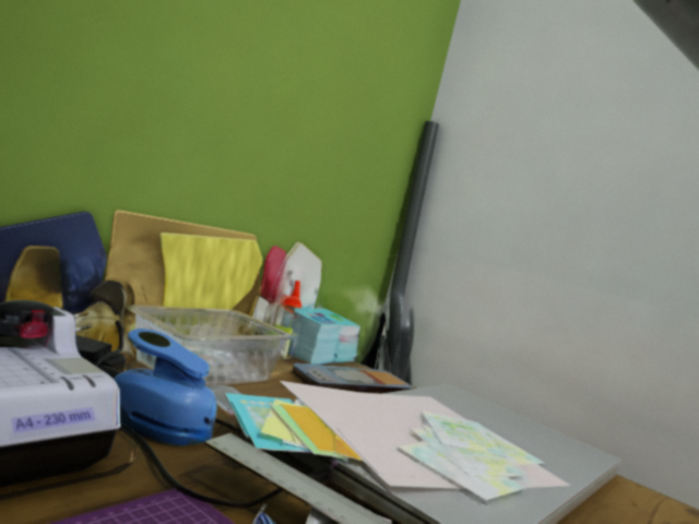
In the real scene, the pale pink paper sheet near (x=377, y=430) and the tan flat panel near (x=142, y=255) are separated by 0.33 metres, point to point.
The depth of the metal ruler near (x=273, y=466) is 0.40 metres.
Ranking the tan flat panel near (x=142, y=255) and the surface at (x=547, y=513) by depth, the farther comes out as the tan flat panel near (x=142, y=255).
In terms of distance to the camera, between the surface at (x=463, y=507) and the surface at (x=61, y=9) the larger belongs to the surface at (x=61, y=9).
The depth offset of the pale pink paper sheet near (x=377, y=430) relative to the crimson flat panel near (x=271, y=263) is -0.26 metres.
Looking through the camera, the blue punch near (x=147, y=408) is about 0.46 metres away.
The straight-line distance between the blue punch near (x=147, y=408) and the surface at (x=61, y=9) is 0.37 metres.
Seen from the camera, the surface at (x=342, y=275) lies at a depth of 0.93 metres.
